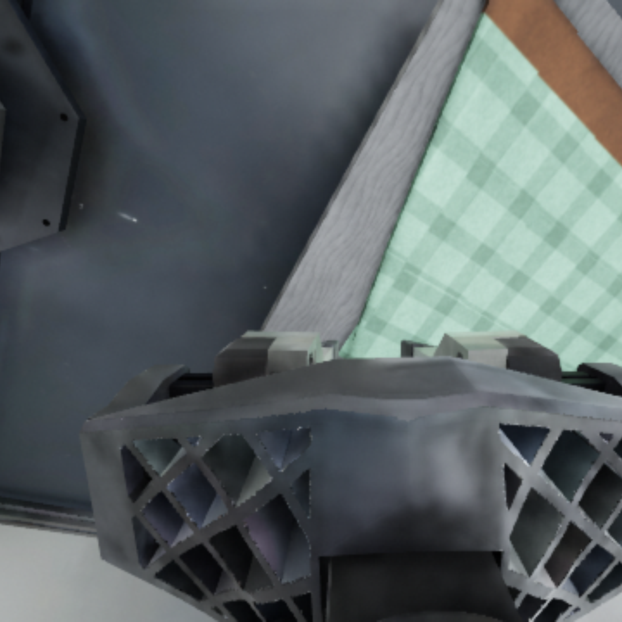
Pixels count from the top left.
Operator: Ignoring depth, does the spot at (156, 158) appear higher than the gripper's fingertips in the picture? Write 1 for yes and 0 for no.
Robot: 1.
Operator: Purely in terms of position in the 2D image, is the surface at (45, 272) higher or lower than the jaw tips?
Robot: In the 2D image, the surface at (45, 272) appears higher than the jaw tips.
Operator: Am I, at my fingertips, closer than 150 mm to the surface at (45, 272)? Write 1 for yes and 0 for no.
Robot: 0
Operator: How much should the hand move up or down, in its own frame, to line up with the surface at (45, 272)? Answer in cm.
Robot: It's 4 cm up in the gripper's frame.
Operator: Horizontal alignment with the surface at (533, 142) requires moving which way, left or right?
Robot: Right, no doubt.
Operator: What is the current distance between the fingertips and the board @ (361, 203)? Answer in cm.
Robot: Estimated at 10 cm.
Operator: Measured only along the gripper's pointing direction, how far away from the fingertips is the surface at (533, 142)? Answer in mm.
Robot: 49 mm more.
